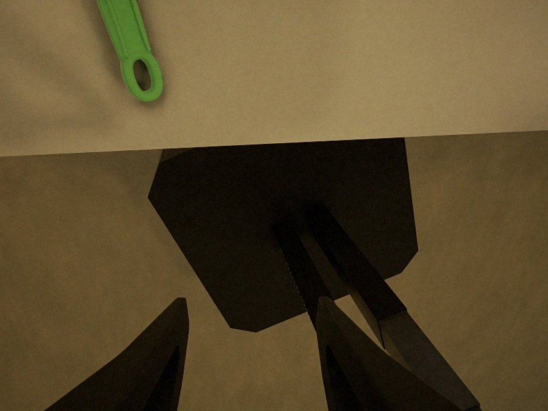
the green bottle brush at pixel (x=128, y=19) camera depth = 130 millimeters
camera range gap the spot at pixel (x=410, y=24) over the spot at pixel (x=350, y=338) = 95 millimeters
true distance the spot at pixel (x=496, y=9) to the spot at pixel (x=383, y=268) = 853 millimeters
